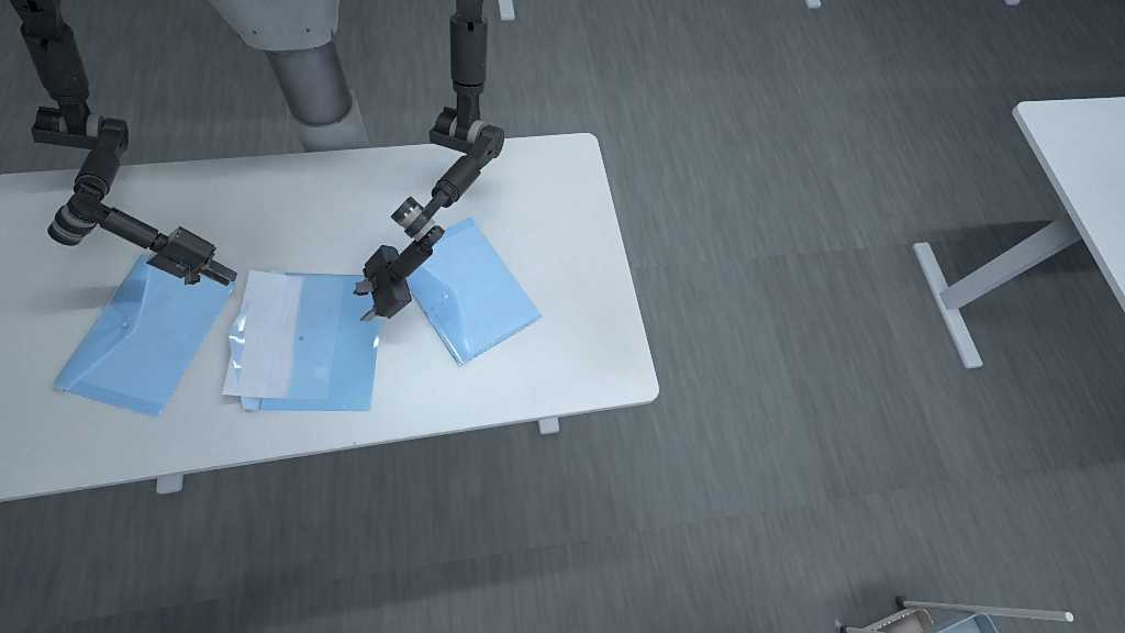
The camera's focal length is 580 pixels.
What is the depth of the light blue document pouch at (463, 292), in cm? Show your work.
Real size ≈ 23.9 cm
Edge pixels: (426, 317), (506, 265)
Size in the image = √((506 − 426)² + (317 − 265)²) = 95 px
Depth = focal length × real size ÷ size in the image = 580 × 23.9 ÷ 95 = 145.9 cm
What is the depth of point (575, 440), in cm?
209.0
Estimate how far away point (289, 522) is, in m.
1.89
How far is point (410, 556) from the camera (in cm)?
188.4
